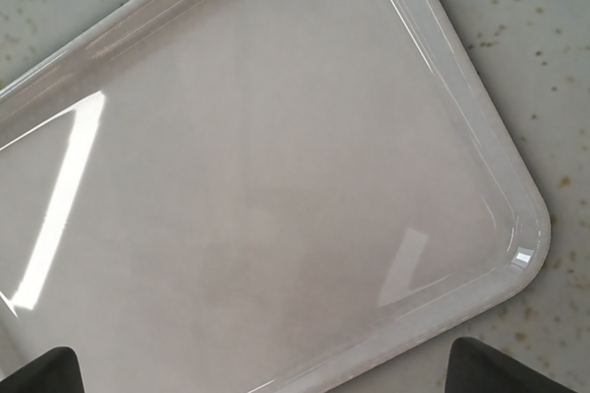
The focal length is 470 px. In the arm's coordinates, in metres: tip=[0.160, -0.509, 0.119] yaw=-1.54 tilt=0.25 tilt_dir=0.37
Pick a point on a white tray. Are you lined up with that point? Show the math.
White tray: at (177, 137)
Spot straight below the gripper: (277, 296)
Error right in the image ≈ -0.045 m
Error up in the image ≈ 0.075 m
Image right, in the arm's axes = (cos(yaw), sin(yaw)) = (cos(-1.54), sin(-1.54)) = (0.031, -1.000)
Image up, in the arm's axes = (-sin(yaw), cos(yaw)) = (1.000, 0.031)
Move = error right × image right + error up × image up = -0.045 × (0.031, -1.000) + 0.075 × (1.000, 0.031) = (0.074, 0.047) m
Goal = tip + move = (0.160, -0.509) + (0.074, 0.047) = (0.234, -0.462) m
Length of the move = √(0.074² + 0.047²) = 0.088 m
Lined up (within 0.02 m)? 0.088 ≥ 0.02, so no
